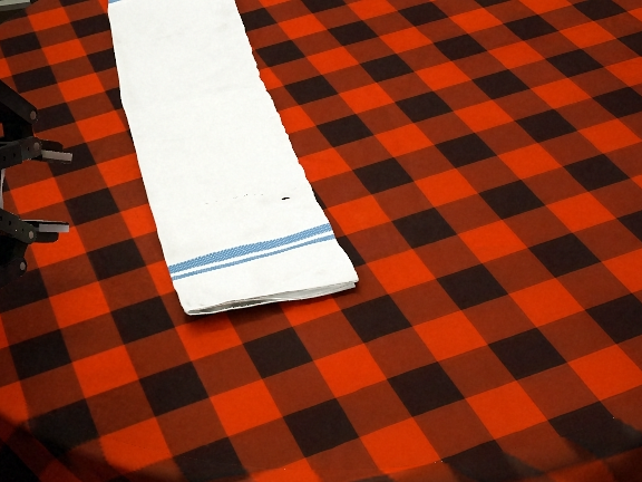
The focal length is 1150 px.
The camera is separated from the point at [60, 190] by 1040mm.
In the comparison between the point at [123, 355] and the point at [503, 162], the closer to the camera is the point at [123, 355].
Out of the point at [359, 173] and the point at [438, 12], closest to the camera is the point at [359, 173].
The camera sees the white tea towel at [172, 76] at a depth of 1165mm.
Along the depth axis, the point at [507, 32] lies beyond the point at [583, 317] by 323mm.
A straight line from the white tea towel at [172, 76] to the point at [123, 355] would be 389mm long.
